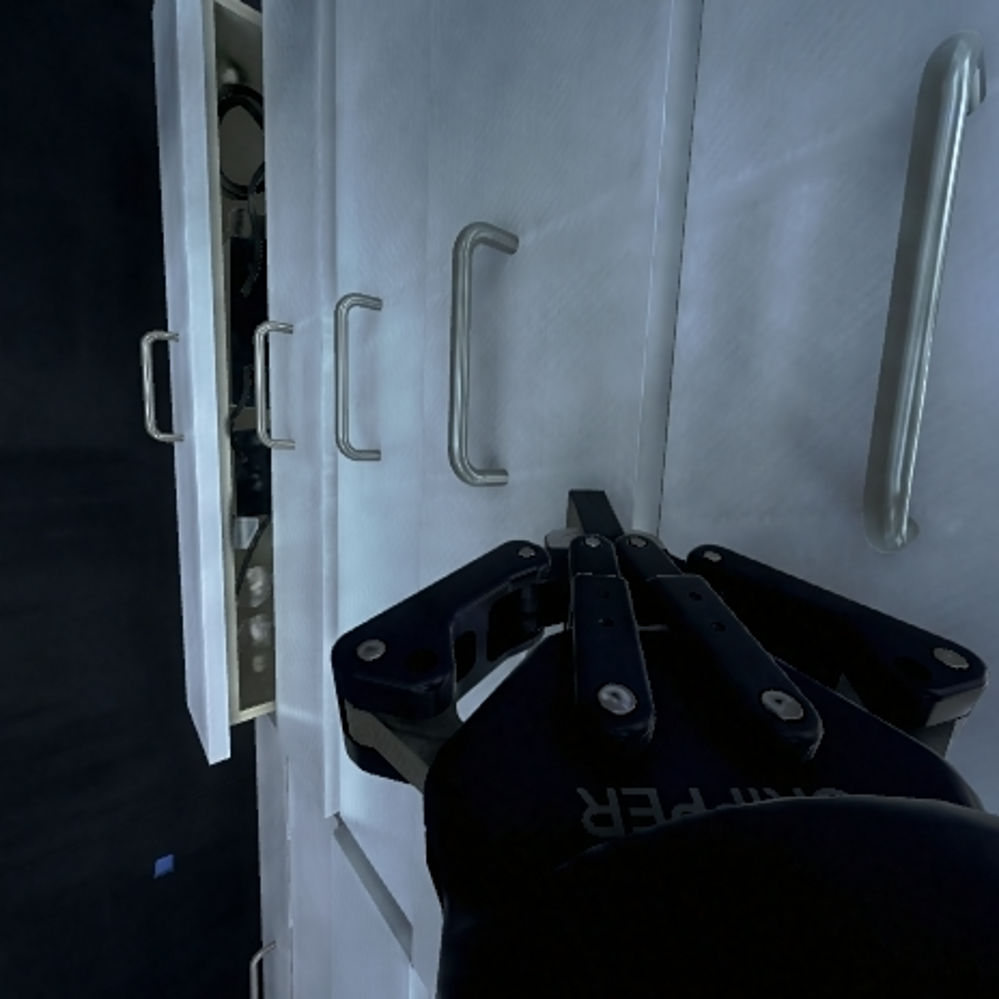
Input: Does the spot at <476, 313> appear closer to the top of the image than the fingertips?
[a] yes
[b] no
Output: [a] yes
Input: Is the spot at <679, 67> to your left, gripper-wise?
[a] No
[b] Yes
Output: [a] No
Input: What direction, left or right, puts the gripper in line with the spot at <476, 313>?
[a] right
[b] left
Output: [b] left
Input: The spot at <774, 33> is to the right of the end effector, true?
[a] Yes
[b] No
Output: [a] Yes
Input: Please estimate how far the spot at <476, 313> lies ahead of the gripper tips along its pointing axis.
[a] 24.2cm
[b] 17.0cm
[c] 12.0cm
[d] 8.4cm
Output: [d] 8.4cm
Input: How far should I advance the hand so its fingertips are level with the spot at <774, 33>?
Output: 2.2cm
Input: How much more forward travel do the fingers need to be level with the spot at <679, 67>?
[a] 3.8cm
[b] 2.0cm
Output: [a] 3.8cm
